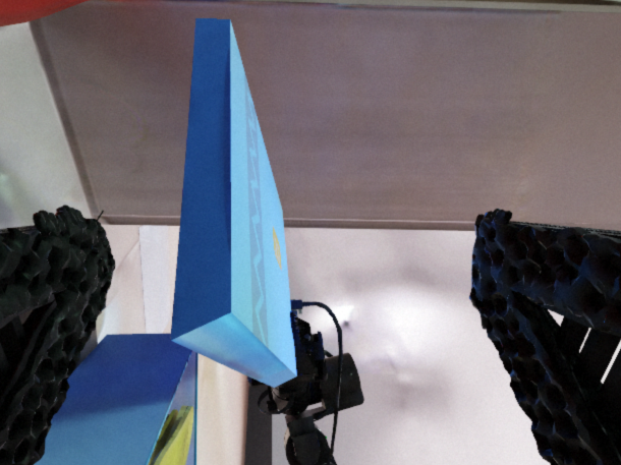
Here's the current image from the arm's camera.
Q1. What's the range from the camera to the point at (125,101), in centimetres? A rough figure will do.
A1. Depth: 47 centimetres.

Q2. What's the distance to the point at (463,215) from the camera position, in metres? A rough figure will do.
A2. It's about 0.64 metres away.

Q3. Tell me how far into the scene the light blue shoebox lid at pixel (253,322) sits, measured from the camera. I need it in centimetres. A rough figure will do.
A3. It's roughly 21 centimetres from the lens.

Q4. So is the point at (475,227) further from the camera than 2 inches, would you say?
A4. yes

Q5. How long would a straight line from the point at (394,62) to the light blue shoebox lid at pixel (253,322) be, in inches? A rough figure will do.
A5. I'd say 16 inches.

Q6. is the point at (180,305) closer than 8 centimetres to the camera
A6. no

